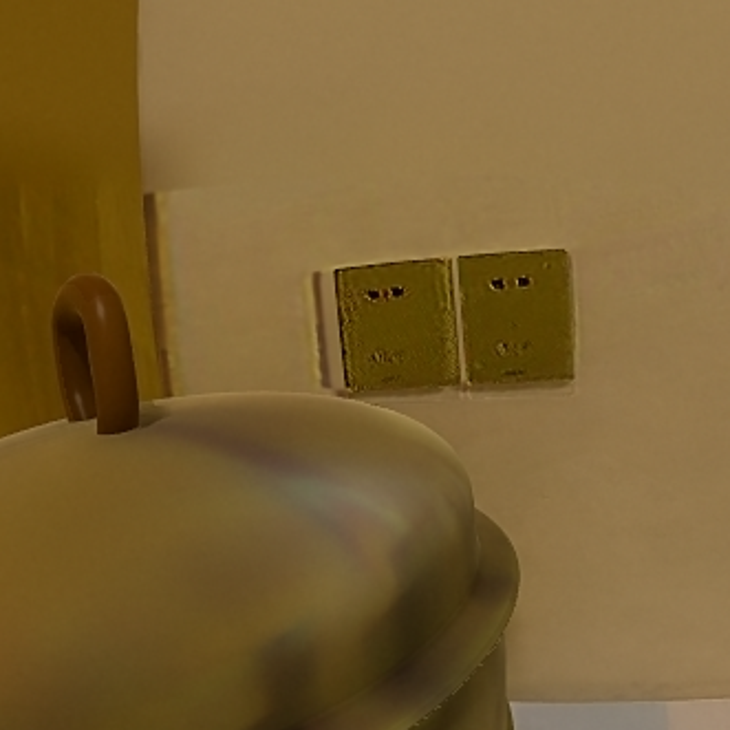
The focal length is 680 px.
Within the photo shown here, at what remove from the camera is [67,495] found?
159 millimetres

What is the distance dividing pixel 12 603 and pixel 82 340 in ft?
0.47

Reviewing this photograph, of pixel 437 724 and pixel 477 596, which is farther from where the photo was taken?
pixel 477 596

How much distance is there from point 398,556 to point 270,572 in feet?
0.11

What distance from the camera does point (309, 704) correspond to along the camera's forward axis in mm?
137

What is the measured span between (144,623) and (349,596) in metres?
0.05

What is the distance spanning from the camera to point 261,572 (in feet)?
0.46

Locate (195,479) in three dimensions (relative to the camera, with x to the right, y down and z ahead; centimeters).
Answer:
(-4.3, 2.7, 16.5)

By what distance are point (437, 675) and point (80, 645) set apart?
86 mm

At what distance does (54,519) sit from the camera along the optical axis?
0.487ft

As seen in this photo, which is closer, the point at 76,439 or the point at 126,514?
the point at 126,514

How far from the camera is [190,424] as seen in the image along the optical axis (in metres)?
0.21

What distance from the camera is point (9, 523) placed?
14.8cm

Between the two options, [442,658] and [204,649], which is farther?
[442,658]

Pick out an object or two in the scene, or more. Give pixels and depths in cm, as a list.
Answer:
- cookware (318, 612): 14.0 cm

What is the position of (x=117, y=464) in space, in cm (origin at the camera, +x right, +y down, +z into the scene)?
(-6.8, 2.5, 17.5)

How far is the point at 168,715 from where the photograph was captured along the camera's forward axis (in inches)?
4.79

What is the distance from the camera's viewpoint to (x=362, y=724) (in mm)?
138
